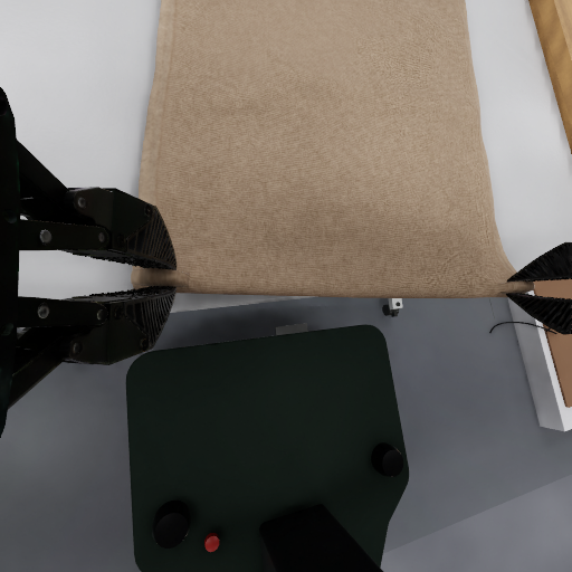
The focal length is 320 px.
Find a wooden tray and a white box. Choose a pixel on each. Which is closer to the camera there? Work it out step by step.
Wooden tray: at (552, 67), depth: about 41.3 cm
White box: at (545, 377), depth: about 127.1 cm
Comparison: 41.3 < 127.1
Closer to the camera: wooden tray
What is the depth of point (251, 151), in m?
0.254
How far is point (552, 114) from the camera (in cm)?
40.3
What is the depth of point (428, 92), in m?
0.324
